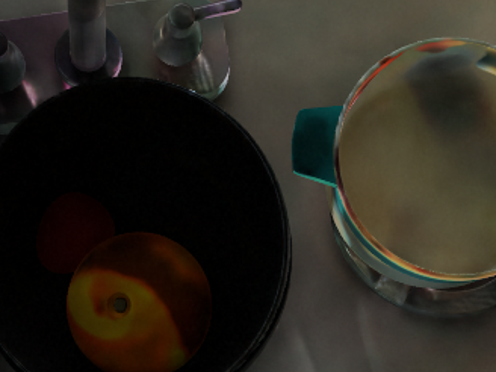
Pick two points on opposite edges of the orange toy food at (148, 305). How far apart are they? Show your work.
Real size ≈ 7.5 cm
Endpoints: (66, 305), (211, 305)
Apparent size = 211 − 66 = 145 px
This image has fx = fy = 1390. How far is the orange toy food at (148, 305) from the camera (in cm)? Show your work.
Distance from the camera = focal length × real size / apparent size = 1390 × 7.5 / 145 = 71.9 cm
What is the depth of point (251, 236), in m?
0.748
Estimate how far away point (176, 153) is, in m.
0.756
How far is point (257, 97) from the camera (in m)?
0.793
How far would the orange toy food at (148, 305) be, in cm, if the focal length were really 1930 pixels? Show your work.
Distance from the camera = focal length × real size / apparent size = 1930 × 7.5 / 145 = 99.8 cm
